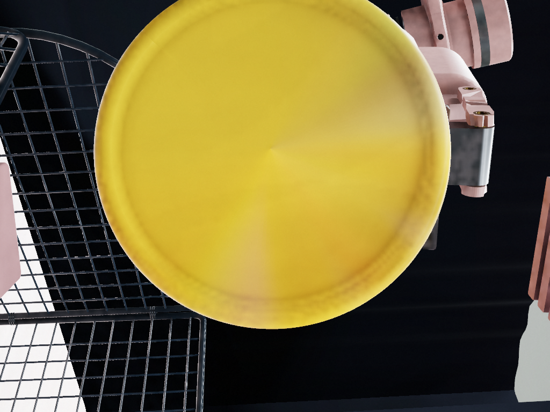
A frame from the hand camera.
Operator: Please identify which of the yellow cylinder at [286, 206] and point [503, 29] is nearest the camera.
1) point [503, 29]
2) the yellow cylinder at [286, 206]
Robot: 2
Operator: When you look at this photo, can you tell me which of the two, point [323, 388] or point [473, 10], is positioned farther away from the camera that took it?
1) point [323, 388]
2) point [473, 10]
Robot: 1
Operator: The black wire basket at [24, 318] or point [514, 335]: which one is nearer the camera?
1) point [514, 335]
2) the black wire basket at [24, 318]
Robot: 2
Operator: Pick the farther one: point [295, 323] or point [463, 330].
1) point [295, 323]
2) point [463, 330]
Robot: 2
